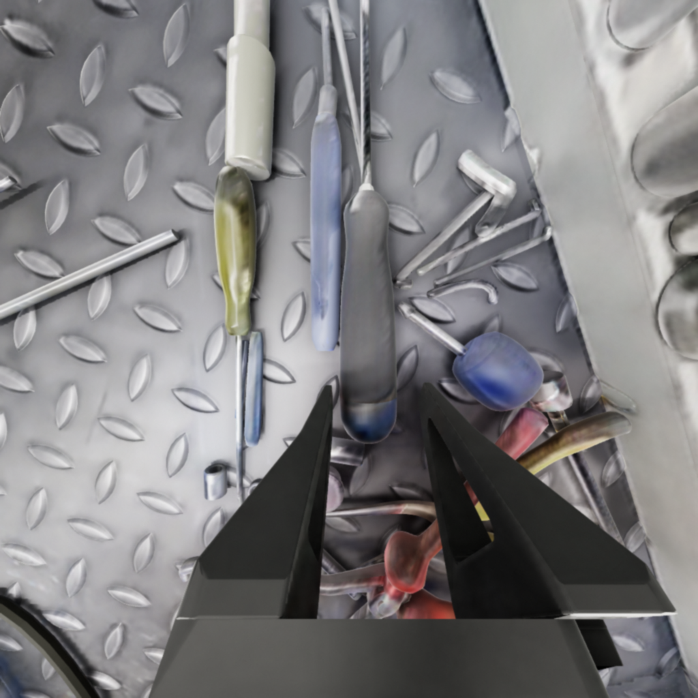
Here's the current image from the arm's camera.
| the spot at pixel (22,684) or the yellow handled pliers located at (580,430) in front | The yellow handled pliers located at (580,430). |
| the blue stubby screwdriver located at (510,370) or the spot at pixel (45,379) in front | The blue stubby screwdriver located at (510,370). |
| distance camera to the dark grey handled screwdriver located at (362,407) | 0.116 m. |
| depth to the hex key located at (449,228) | 0.129 m. |
| camera depth of the spot at pixel (612,677) | 0.168 m. |
